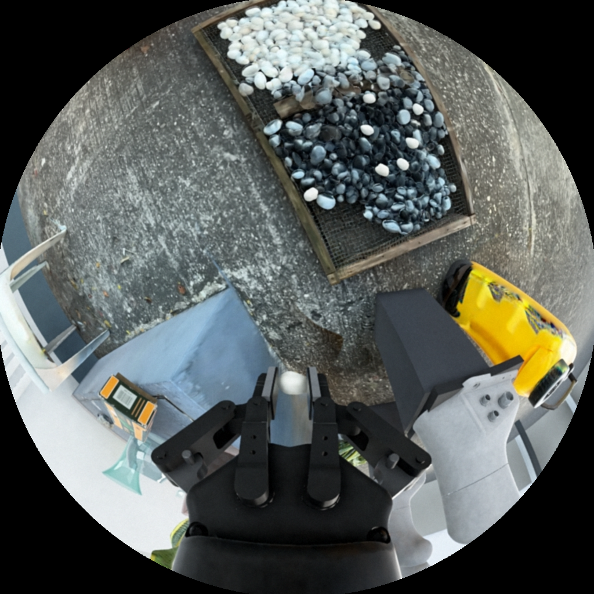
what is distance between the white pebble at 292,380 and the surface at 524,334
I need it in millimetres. 424
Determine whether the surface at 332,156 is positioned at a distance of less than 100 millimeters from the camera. no
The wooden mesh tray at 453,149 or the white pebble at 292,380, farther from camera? wooden mesh tray
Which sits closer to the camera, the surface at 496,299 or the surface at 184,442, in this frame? surface at 184,442
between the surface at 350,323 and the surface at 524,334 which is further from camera surface at 350,323
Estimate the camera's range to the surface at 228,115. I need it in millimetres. 304
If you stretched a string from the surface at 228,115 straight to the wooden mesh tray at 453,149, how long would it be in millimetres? 476
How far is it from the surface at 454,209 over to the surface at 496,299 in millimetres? 239
